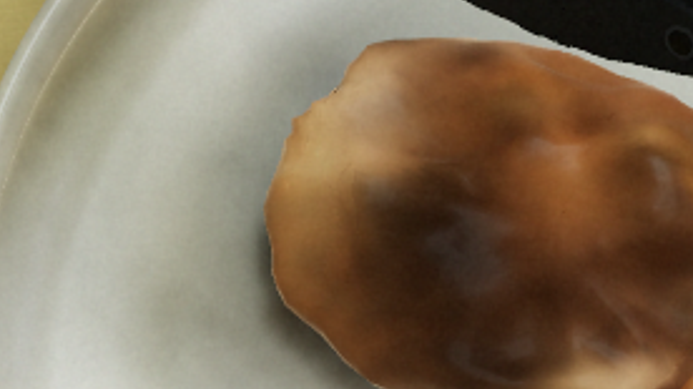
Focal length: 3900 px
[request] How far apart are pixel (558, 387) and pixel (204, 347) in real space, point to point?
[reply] Around 6 cm, point to point.
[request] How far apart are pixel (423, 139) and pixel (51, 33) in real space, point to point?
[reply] Around 6 cm, point to point.
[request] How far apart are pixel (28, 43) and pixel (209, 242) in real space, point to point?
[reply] Around 4 cm, point to point.
